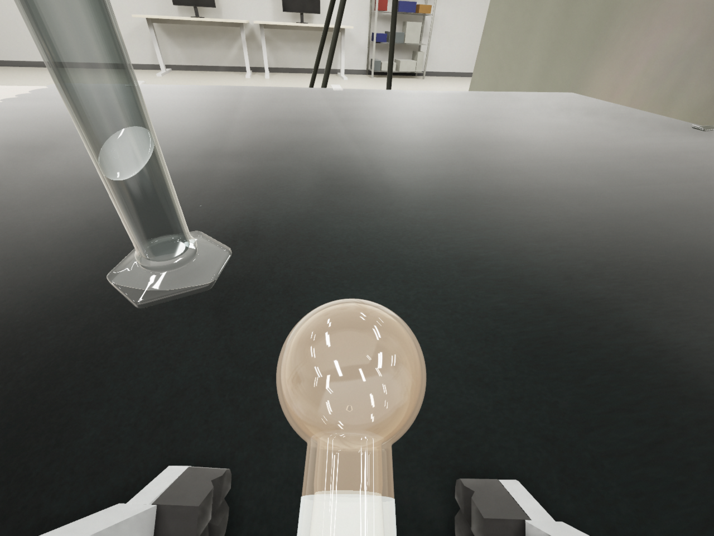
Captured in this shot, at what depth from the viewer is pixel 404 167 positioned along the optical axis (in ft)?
1.05

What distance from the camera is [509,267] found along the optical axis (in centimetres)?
19.2

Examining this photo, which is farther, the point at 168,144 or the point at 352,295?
the point at 168,144

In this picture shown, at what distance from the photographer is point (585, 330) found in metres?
0.15

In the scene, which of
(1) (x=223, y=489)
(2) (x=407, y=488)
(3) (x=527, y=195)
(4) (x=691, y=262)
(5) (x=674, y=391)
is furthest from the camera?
(3) (x=527, y=195)

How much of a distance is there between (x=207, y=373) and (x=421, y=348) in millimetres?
92

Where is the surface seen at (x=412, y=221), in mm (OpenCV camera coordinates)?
(42, -35, 232)

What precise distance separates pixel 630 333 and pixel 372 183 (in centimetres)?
20.8

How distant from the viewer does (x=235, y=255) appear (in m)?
0.19

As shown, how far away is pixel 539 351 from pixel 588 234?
0.14 metres

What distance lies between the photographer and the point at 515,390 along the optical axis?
127 mm

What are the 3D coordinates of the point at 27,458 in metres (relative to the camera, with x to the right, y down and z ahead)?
(-0.107, 0.062, 0.100)

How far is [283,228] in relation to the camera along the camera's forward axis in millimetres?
216

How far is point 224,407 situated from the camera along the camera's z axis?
0.381 ft

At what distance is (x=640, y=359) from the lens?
14.2cm

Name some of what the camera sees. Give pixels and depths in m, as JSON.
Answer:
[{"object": "round bottom flask", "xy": [346, 421], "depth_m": 0.079}, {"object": "graduated cylinder", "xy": [116, 150], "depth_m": 0.125}]

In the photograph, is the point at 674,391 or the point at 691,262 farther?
the point at 691,262

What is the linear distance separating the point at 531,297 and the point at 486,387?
0.230ft
